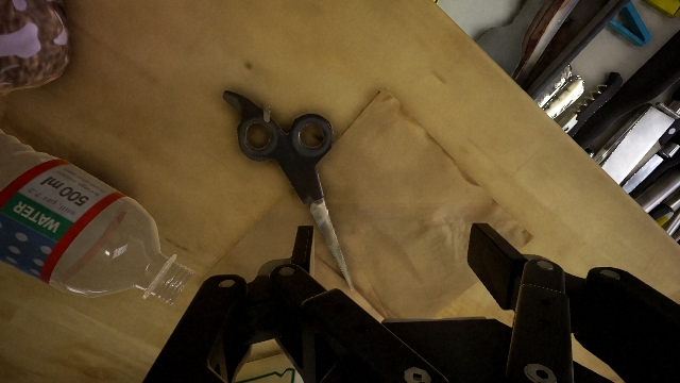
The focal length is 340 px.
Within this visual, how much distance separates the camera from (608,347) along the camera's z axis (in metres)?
0.111

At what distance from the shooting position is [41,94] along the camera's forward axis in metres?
0.212

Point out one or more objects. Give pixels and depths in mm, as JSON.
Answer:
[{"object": "corkscrew", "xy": [581, 115], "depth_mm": 404}, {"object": "black scissors", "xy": [304, 171], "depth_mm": 229}, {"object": "clear plastic bottle", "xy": [102, 225], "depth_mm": 194}]

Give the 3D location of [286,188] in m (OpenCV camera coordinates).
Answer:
(-0.038, -0.002, 0.242)

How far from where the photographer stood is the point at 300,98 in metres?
0.216

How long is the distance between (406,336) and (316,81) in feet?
0.545

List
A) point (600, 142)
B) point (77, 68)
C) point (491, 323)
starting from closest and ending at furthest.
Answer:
point (491, 323)
point (77, 68)
point (600, 142)

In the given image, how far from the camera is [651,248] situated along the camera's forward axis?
0.271m

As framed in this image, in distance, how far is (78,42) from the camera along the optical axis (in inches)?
7.88

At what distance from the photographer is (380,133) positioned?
22.4 centimetres

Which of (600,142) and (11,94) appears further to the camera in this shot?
(600,142)

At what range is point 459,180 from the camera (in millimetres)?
240

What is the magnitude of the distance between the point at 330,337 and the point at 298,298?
2.0cm

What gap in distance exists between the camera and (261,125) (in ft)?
0.731

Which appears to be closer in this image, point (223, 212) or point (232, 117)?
point (232, 117)

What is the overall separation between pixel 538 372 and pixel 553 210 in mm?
221

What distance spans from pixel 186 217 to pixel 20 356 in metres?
0.221

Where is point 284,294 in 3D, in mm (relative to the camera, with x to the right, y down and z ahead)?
(-17, 31, 103)
